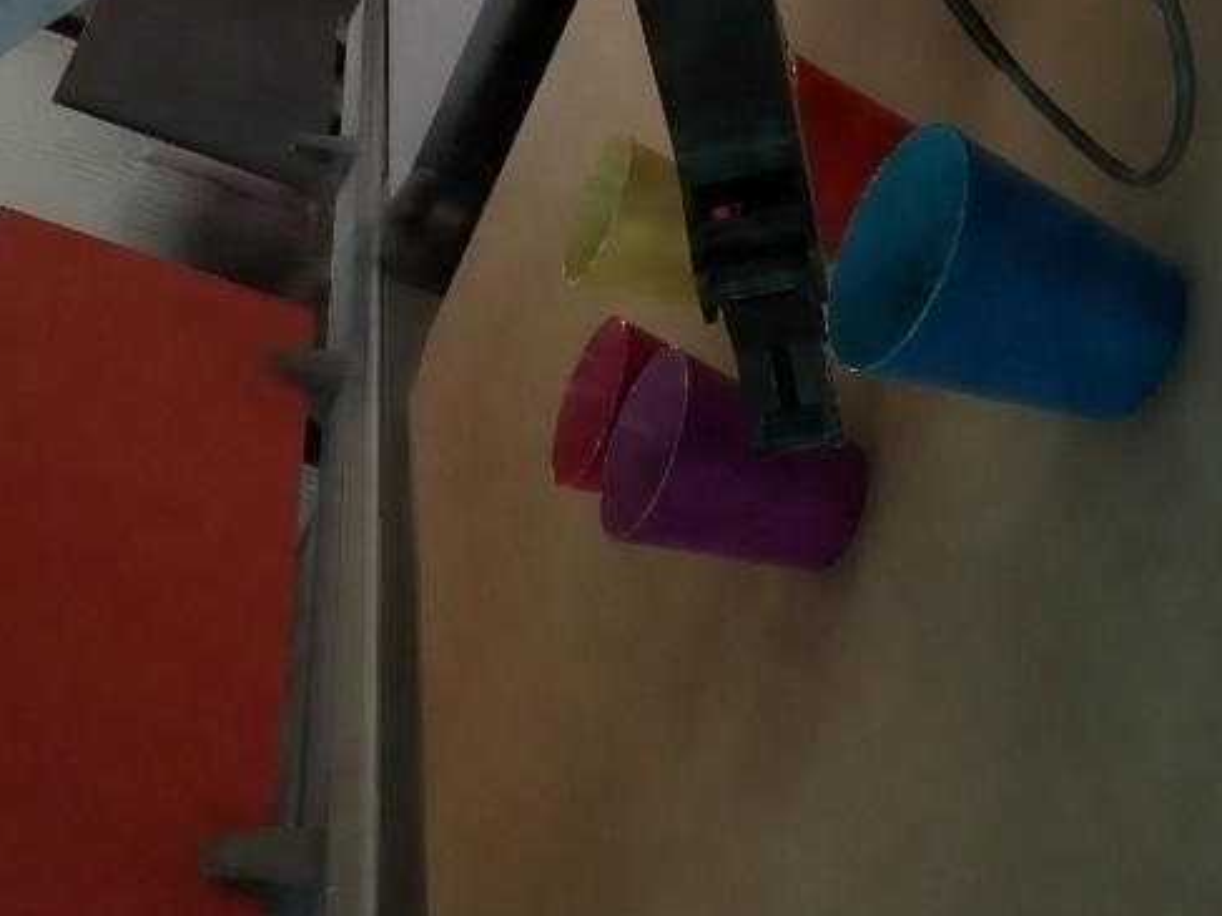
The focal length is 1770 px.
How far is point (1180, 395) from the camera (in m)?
0.490
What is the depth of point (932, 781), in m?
0.544
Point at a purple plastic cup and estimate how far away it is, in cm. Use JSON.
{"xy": [786, 503], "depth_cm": 63.2}
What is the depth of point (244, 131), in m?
1.999
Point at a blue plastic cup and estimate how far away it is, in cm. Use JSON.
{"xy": [992, 234], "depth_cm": 46.8}
